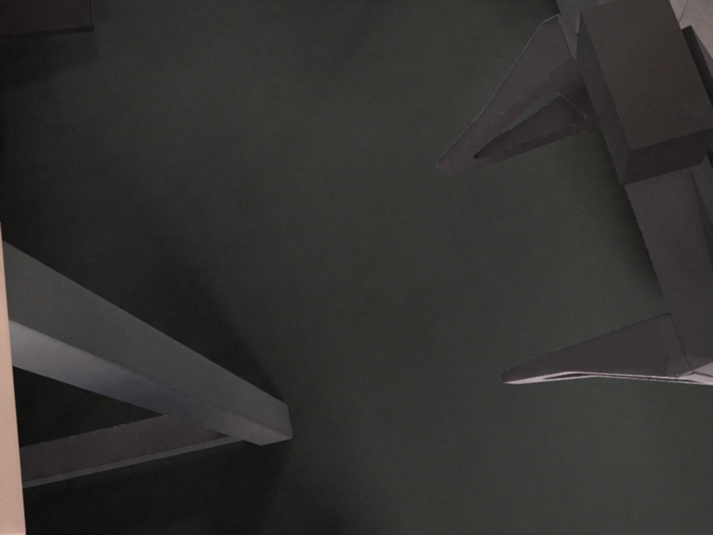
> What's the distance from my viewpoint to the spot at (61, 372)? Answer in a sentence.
The depth is 48.7 cm.
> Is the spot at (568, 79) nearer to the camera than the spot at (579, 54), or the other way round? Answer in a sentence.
It's the spot at (579, 54).
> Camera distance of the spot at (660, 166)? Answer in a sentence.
The spot at (660, 166) sits about 23.0 cm away.
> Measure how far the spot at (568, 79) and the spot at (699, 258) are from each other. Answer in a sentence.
It comes to 8.5 cm.
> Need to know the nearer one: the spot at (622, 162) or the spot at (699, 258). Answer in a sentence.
I'd say the spot at (622, 162).
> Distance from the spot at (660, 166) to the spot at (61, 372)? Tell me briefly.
Roughly 36.7 cm in a straight line.
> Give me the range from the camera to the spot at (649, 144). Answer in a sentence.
The spot at (649, 144) sits about 21.4 cm away.
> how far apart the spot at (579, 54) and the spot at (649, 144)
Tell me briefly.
Close to 4.3 cm.
